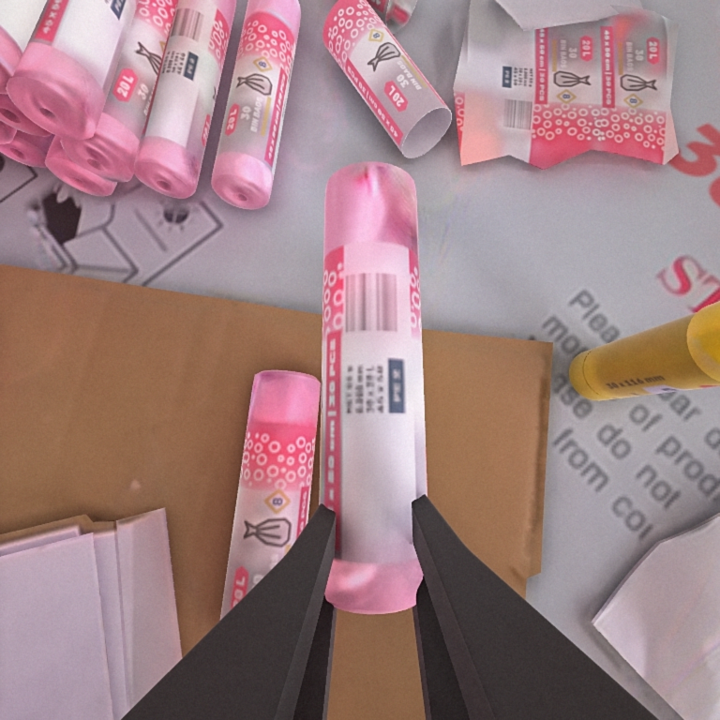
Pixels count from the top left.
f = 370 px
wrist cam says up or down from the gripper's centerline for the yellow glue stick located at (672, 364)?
The answer is up.

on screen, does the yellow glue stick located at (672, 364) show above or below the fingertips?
The yellow glue stick located at (672, 364) appears above the fingertips in the image.

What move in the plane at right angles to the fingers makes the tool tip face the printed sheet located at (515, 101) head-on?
Shift 7.6 cm to the right and 12.8 cm up.

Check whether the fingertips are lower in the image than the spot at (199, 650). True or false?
False.

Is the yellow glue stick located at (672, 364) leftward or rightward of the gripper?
From what I can see, right.

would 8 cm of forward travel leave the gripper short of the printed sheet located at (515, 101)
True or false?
True

